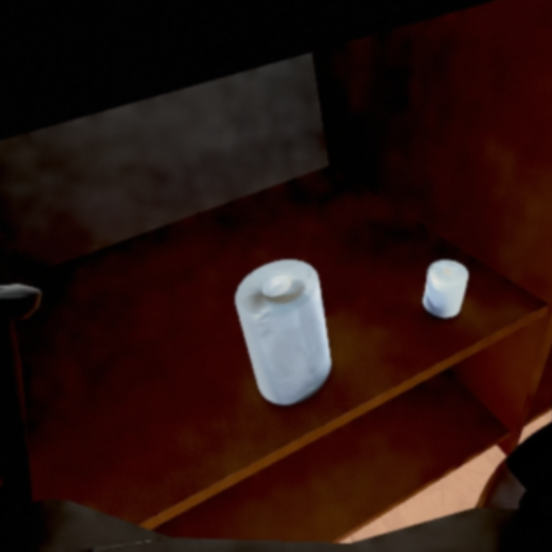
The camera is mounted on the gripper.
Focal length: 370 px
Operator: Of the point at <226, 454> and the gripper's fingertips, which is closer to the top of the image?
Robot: the gripper's fingertips
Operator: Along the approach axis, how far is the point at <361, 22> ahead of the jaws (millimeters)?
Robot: ~18 mm
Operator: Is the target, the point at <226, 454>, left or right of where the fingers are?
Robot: left
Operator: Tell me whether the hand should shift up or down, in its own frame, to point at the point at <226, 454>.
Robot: down
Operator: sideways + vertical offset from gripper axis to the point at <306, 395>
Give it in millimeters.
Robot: 1 mm right, 195 mm down
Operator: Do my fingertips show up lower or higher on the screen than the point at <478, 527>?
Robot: higher
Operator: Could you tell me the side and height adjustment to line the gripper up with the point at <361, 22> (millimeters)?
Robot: 19 mm right, 103 mm up
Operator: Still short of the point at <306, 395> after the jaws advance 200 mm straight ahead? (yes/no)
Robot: yes
